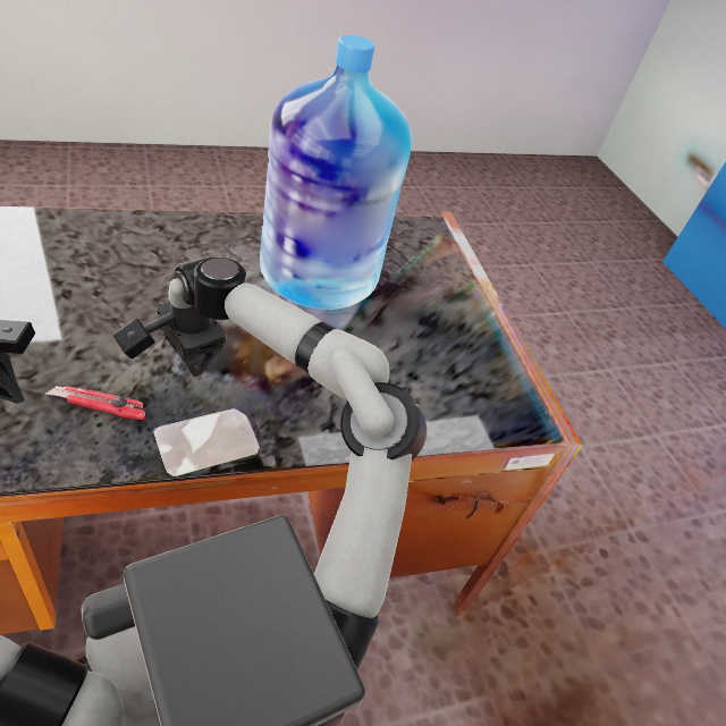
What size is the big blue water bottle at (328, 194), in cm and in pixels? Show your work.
Real span ≈ 44.1 cm
Opposite edges: (307, 307), (353, 71)
Span in pixels = sqrt((353 - 307)^2 + (307 - 71)^2) = 240 px
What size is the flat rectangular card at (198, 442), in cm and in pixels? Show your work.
Real span ≈ 15.2 cm
Opposite edges: (160, 453), (251, 428)
Span in pixels = sqrt((251 - 160)^2 + (453 - 428)^2) = 94 px
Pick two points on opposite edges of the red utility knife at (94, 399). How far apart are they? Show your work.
Real span ≈ 15.5 cm
Opposite edges: (54, 388), (143, 412)
Span in pixels = sqrt((143 - 54)^2 + (412 - 388)^2) = 92 px
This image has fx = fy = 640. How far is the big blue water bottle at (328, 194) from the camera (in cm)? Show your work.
Distance = focal length * real span / span in pixels = 640 * 44.1 / 240 = 117.6 cm
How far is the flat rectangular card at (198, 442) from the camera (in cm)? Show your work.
Distance = focal length * real span / span in pixels = 640 * 15.2 / 94 = 103.5 cm
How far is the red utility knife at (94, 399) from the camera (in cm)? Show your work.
Distance = focal length * real span / span in pixels = 640 * 15.5 / 92 = 107.8 cm
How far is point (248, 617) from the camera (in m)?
0.382
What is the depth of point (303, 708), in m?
0.353
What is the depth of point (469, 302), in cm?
143.0
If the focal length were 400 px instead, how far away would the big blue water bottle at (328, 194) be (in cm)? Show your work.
Distance = focal length * real span / span in pixels = 400 * 44.1 / 240 = 73.5 cm
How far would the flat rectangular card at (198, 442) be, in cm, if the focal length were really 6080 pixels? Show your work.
Distance = focal length * real span / span in pixels = 6080 * 15.2 / 94 = 983.1 cm
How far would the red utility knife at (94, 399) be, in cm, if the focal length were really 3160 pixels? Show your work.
Distance = focal length * real span / span in pixels = 3160 * 15.5 / 92 = 532.4 cm
